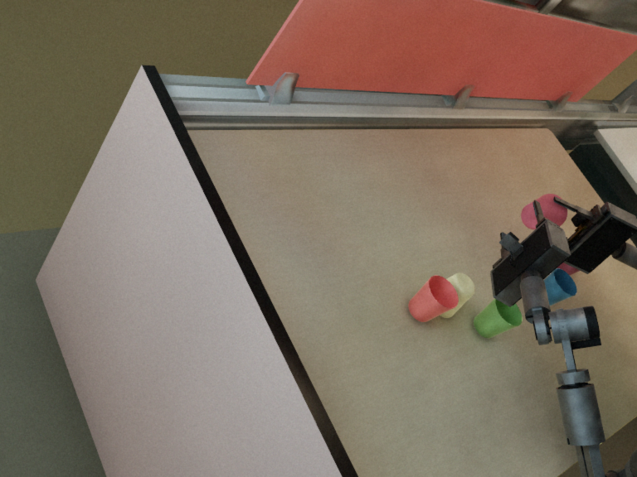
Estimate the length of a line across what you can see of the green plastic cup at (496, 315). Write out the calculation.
Actual size: about 10.2 cm
Endpoints: (474, 325), (518, 307)
Apparent size = sqrt((518 - 474)^2 + (325 - 307)^2) = 48 px
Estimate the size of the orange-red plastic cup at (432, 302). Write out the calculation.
Actual size: about 10.3 cm
Endpoints: (416, 319), (451, 284)
Apparent size = sqrt((451 - 416)^2 + (319 - 284)^2) = 49 px
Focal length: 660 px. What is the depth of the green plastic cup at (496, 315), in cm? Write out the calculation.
Distance = focal length * actual size / apparent size = 660 * 10.2 / 48 = 140.2 cm
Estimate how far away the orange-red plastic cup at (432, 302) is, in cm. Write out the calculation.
Distance = focal length * actual size / apparent size = 660 * 10.3 / 49 = 138.7 cm
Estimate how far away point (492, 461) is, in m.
1.253
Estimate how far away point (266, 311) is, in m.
1.077
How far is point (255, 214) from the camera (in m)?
1.282
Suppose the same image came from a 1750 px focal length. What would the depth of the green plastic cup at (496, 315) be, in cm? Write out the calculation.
Distance = focal length * actual size / apparent size = 1750 * 10.2 / 48 = 371.9 cm
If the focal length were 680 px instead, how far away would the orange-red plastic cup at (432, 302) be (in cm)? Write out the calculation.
Distance = focal length * actual size / apparent size = 680 * 10.3 / 49 = 142.9 cm
